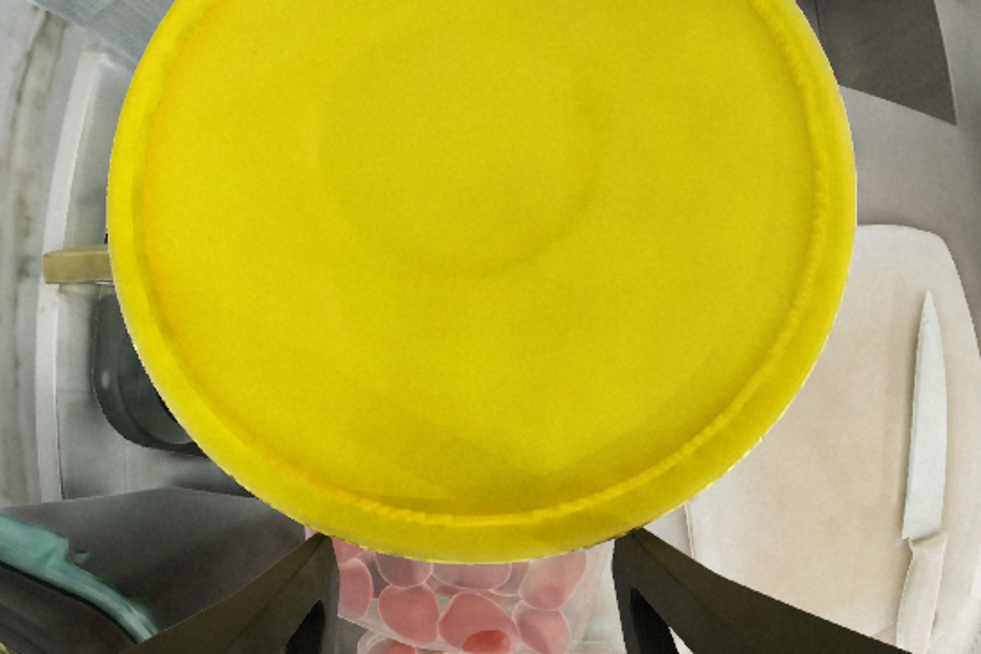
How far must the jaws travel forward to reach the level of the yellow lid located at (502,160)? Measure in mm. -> 19 mm or so.
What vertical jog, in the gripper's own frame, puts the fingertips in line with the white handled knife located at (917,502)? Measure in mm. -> The TCP, moving up or down in gripper coordinates to center on the white handled knife located at (917,502), needs to go 96 mm down.
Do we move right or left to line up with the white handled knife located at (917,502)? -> Confirmed: right.
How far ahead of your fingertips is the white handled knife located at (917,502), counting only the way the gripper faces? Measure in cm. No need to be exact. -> That'd be 10 cm.
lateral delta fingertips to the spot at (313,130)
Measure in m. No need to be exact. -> Something like 0.03 m to the left.
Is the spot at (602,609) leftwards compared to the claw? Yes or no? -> No
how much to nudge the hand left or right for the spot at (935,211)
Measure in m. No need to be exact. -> Roughly 0.30 m to the right for the spot at (935,211).
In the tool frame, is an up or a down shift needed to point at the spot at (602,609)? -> For pointing at the spot at (602,609), the required vertical shift in the end effector's frame is down.
